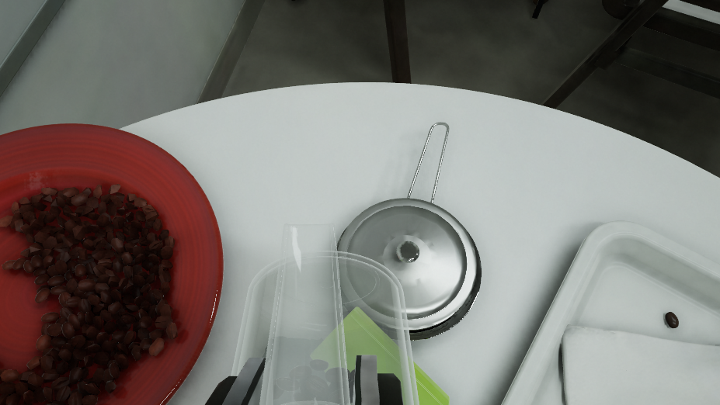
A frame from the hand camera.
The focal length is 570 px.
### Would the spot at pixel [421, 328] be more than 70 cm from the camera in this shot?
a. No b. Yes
a

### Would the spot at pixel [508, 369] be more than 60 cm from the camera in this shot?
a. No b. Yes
a

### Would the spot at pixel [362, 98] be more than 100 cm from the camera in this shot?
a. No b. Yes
a

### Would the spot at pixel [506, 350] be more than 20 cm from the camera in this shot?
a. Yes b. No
a

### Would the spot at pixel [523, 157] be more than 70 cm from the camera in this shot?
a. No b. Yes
a

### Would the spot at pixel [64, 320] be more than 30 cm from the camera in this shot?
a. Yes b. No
a

